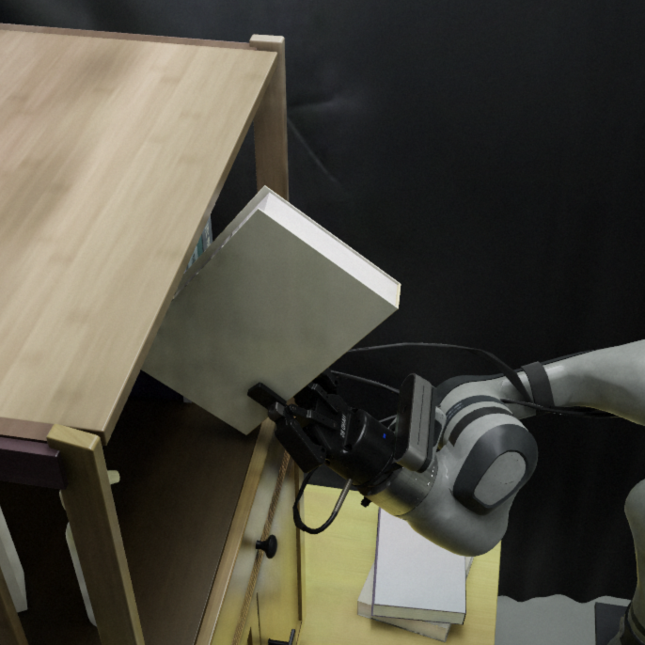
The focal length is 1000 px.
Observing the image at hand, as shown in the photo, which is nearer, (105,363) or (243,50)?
(105,363)

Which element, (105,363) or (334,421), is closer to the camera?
(105,363)

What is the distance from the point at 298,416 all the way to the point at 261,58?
37.3cm

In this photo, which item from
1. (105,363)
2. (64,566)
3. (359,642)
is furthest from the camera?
(359,642)

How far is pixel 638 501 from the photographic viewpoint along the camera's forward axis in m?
1.504

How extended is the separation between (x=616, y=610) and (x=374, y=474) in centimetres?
89.5

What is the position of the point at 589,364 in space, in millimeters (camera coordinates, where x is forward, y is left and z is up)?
(1223, -326, -51)

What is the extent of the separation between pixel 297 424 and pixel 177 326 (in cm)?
16.4

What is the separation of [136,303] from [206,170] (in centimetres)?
17.8

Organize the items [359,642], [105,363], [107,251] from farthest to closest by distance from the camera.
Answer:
[359,642] > [107,251] > [105,363]

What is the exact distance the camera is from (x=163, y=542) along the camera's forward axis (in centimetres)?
102.6

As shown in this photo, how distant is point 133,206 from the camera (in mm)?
806

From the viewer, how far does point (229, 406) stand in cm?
109.3

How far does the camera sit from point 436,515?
1143 millimetres

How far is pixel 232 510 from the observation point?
1058mm

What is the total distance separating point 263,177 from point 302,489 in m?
0.366

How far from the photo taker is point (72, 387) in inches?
25.57

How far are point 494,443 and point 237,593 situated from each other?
32.7 cm

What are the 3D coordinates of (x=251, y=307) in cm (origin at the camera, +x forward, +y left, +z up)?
(99.0, 7.0, 1.4)

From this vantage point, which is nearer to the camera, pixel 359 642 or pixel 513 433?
pixel 513 433

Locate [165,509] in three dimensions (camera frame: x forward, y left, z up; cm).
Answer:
(105.9, 16.7, -19.7)

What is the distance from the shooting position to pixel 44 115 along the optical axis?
0.918m

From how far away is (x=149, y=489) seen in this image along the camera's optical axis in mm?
1079
